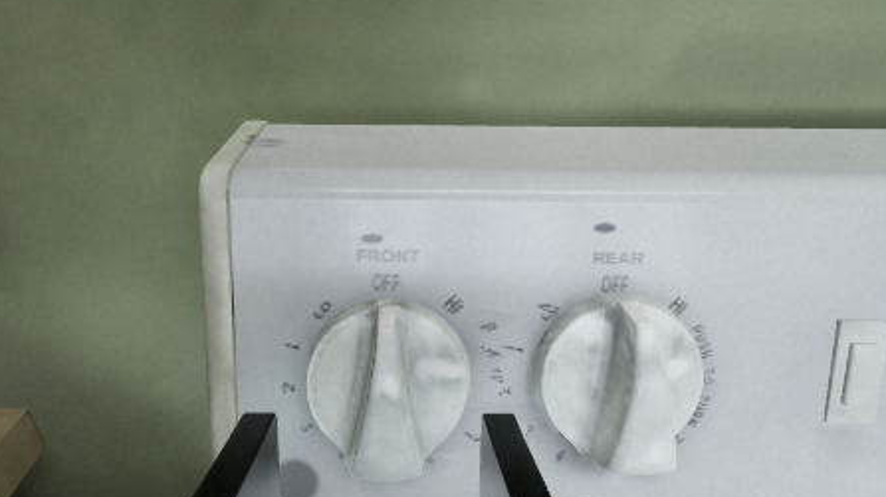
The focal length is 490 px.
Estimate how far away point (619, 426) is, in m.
0.139
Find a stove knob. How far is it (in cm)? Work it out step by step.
Position in the image: (359, 387)
Opposite edges: (387, 298), (387, 480)
Apparent span = 480 - 298 = 182 px
True span ≈ 5.1 cm
Distance from the camera = focal length × true span / apparent span = 490 × 5.1 / 182 = 13.7 cm
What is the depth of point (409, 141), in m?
0.180
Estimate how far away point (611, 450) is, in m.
0.140
